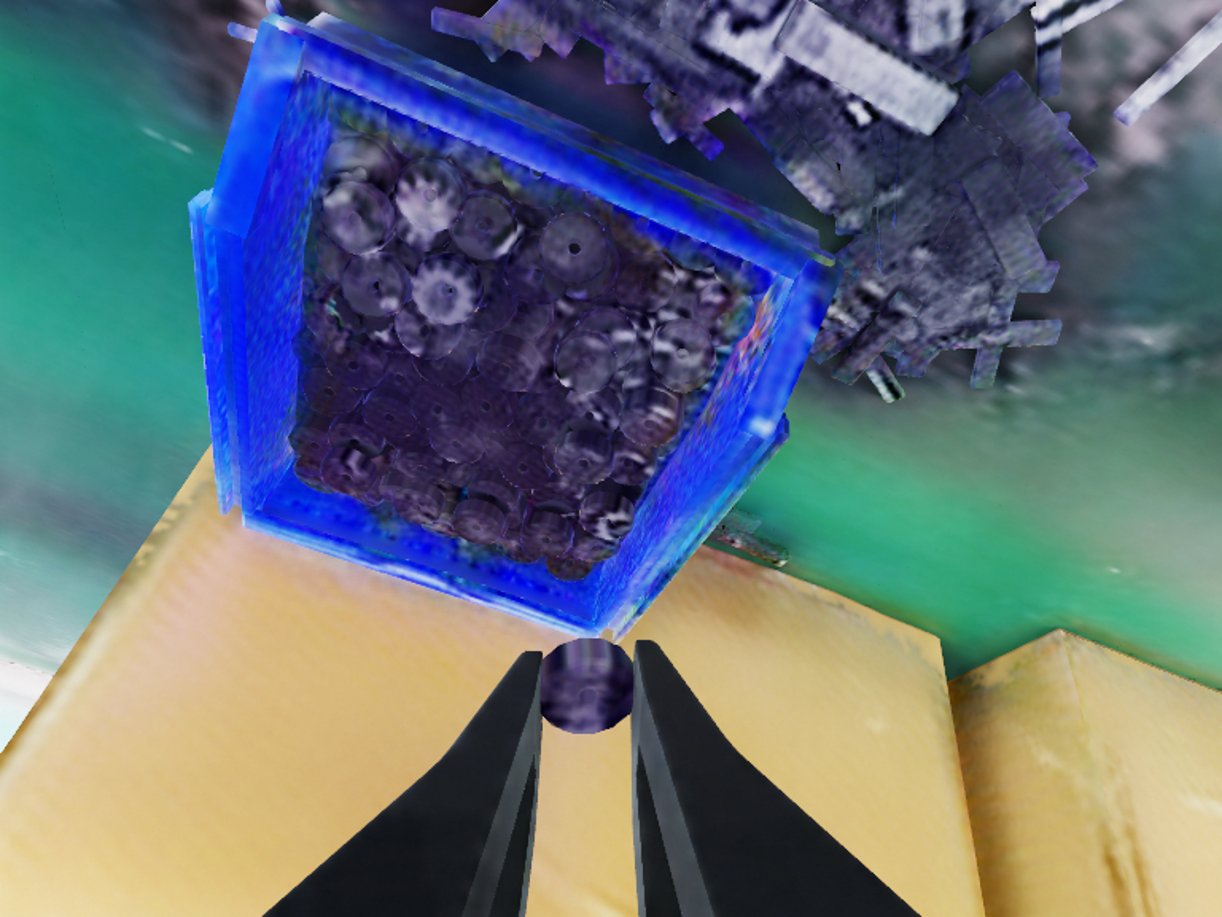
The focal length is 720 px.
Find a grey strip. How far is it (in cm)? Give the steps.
Pixel: (887, 91)
Edge pixels: (786, 21), (948, 114)
Span in the image = sqrt((948 - 786)^2 + (114 - 21)^2) = 187 px
Real span: about 3.9 cm
Depth = focal length * real span / span in the image = 720 * 3.9 / 187 = 15.0 cm
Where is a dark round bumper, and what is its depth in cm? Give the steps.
Pixel: (602, 694)
Edge pixels: (587, 638), (587, 733)
Span in the image = 733 - 638 = 95 px
Real span: about 1.5 cm
Depth = focal length * real span / span in the image = 720 * 1.5 / 95 = 11.4 cm
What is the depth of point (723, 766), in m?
0.070
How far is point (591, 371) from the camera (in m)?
0.170
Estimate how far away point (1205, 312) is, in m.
0.181
